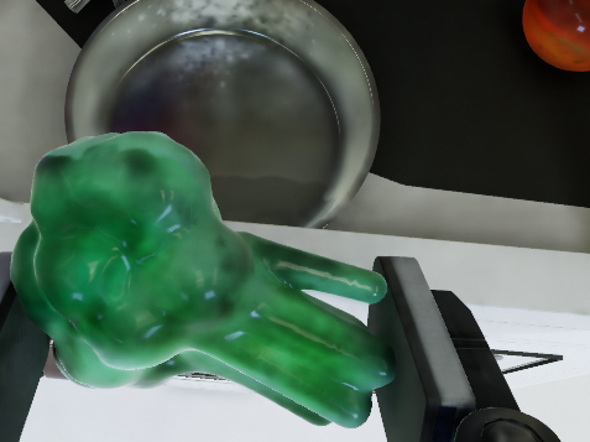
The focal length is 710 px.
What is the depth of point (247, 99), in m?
0.241
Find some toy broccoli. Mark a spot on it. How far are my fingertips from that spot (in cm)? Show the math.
Where the fingertips would meet: at (205, 288), depth ≈ 13.1 cm
Toy broccoli: at (245, 316), depth ≈ 10.3 cm
Ahead = object depth - fingertip depth = 10.3 - 13.1 = -2.8 cm
Right of the fingertips ≈ 0.6 cm
Down from the fingertips ≈ 0.0 cm
Straight-line distance = √(ahead² + right² + down²) = √((-2.8)² + 0.6² + 0.0²) = 2.9 cm
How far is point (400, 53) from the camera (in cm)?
25.1
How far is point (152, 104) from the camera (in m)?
0.239
